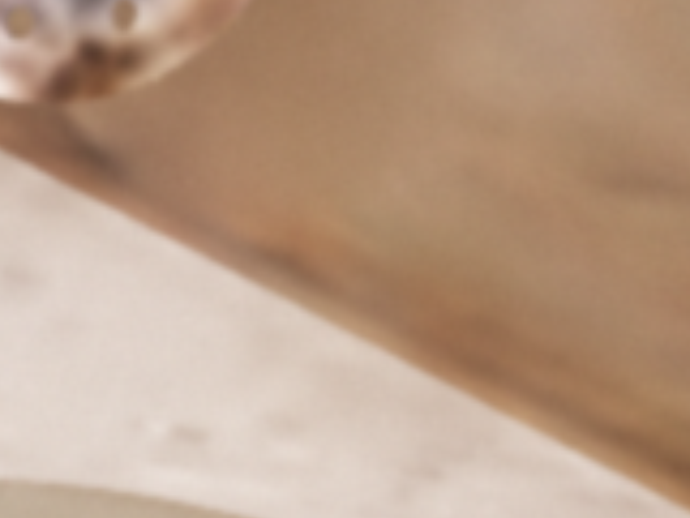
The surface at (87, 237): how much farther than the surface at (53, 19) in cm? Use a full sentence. Along the depth axis, the surface at (87, 237) lies beyond the surface at (53, 19) by 7 centimeters.
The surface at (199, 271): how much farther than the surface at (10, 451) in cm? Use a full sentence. Along the depth axis, the surface at (199, 271) lies beyond the surface at (10, 451) by 3 centimeters.
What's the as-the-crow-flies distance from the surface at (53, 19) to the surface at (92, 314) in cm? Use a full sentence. The actual distance between the surface at (53, 19) and the surface at (92, 314) is close to 6 centimeters.
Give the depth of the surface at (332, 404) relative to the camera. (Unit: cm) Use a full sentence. The z-distance from the camera to the surface at (332, 404) is 18 centimeters.
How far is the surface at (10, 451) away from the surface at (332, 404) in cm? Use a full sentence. The distance separating the surface at (10, 451) and the surface at (332, 404) is roughly 3 centimeters.
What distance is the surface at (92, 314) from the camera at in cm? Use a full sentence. Seen from the camera, the surface at (92, 314) lies at a depth of 19 centimeters.
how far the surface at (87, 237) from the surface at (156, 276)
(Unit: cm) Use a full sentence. The surface at (156, 276) lies at a distance from the surface at (87, 237) of about 1 centimeter.
